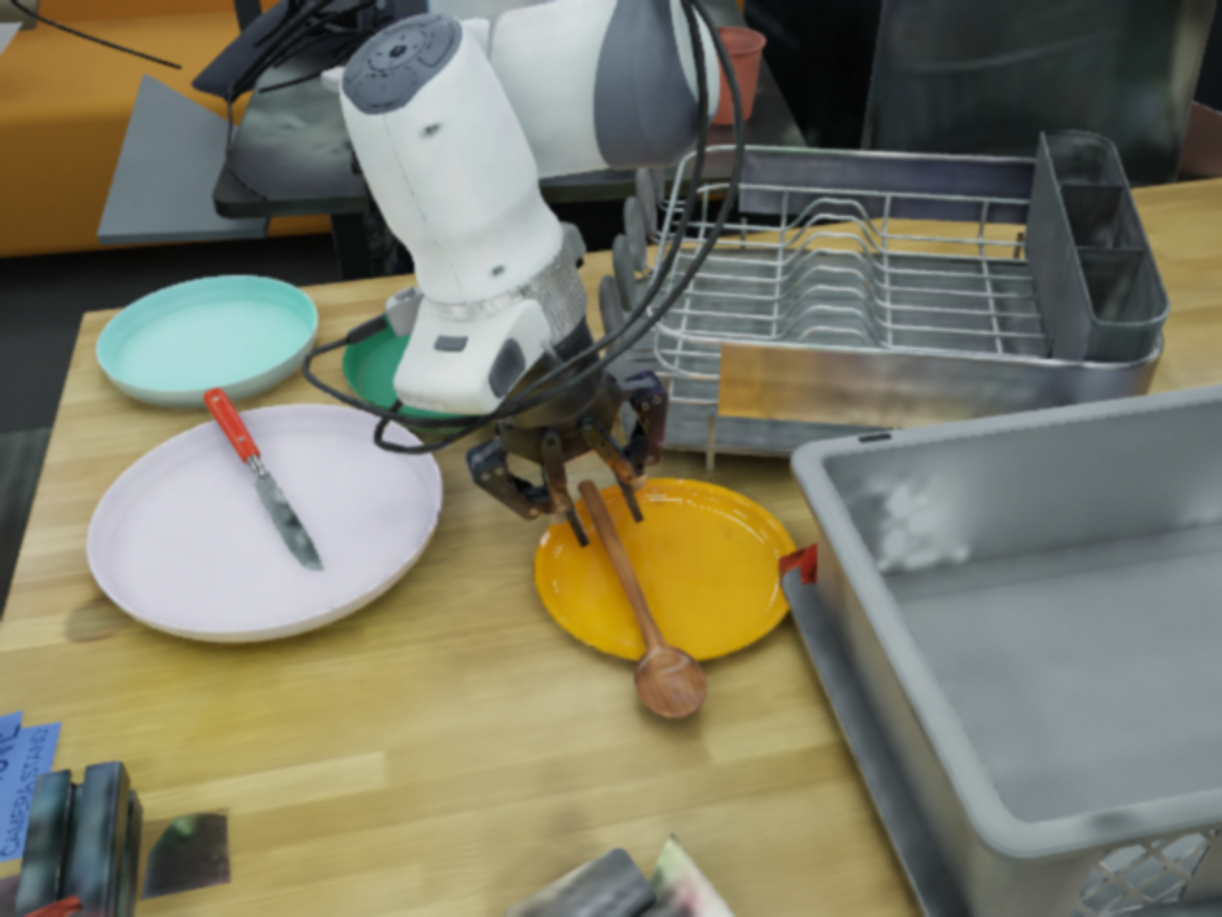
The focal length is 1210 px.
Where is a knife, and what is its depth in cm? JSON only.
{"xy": [306, 554], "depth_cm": 83.4}
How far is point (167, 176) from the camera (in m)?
1.424
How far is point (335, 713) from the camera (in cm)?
73.2
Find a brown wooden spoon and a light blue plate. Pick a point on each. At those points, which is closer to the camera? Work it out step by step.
Brown wooden spoon: pixel (682, 696), depth ≈ 71.3 cm
Light blue plate: pixel (147, 352), depth ≈ 104.8 cm
Compare the depths: 71.3 < 104.8
Closer to the camera: brown wooden spoon
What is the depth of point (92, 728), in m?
0.727
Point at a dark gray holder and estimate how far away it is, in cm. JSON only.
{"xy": [1070, 209], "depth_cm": 94.5}
